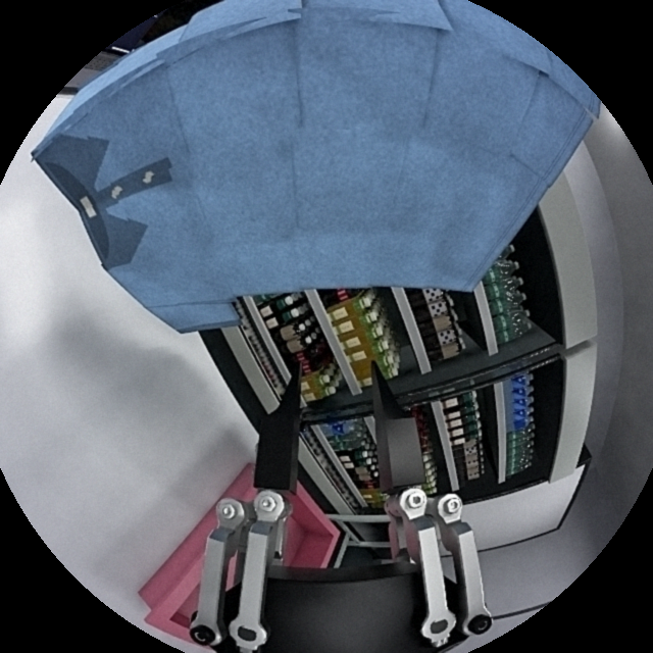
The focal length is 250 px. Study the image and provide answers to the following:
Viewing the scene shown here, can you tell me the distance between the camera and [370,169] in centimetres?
14.7

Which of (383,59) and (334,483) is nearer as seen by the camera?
(383,59)

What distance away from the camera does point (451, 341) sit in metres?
1.010

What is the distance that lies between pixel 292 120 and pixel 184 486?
442 mm

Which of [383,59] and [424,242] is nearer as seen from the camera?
[383,59]

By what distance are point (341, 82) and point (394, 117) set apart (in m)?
0.041

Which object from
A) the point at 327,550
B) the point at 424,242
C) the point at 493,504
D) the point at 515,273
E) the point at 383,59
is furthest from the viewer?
the point at 493,504

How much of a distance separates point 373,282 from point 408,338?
132.7cm

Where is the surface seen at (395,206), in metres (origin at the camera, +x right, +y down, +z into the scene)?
(0.055, -0.095, 0.174)

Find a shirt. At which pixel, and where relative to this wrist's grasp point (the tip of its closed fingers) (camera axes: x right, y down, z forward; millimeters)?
(228,152), offset (-72, -135, 13)

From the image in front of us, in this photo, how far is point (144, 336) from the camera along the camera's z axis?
30.2 cm

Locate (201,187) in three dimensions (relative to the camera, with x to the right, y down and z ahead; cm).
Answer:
(-9.4, -10.5, 14.7)

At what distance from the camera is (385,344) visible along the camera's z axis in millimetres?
1072

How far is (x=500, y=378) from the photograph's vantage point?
0.842m

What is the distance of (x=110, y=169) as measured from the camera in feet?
0.354

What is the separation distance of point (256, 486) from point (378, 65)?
20.9cm

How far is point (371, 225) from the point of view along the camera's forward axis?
19.1 cm

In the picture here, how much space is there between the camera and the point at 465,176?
0.143 meters
